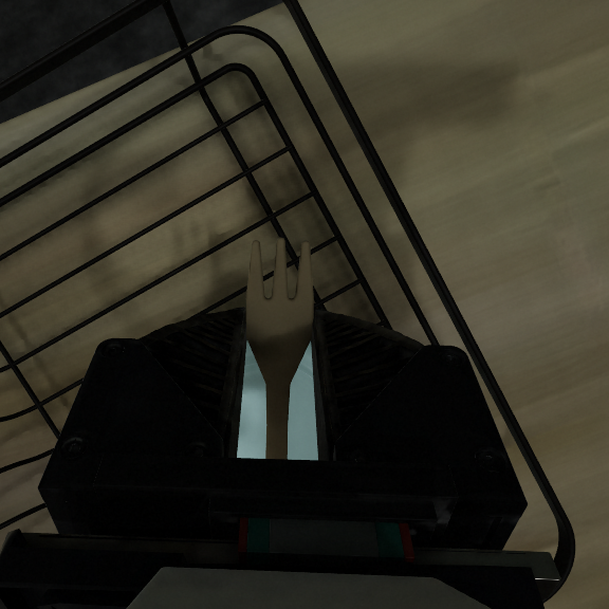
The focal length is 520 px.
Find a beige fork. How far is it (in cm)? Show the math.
Location: (289, 325)
Edges: (250, 348), (306, 348)
Span in the image = 306 − 250 = 56 px
True span ≈ 2.1 cm
Distance = focal length × true span / span in the image = 520 × 2.1 / 56 = 19.5 cm
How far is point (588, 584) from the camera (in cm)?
32.7
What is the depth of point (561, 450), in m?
0.316
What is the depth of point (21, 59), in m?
1.099
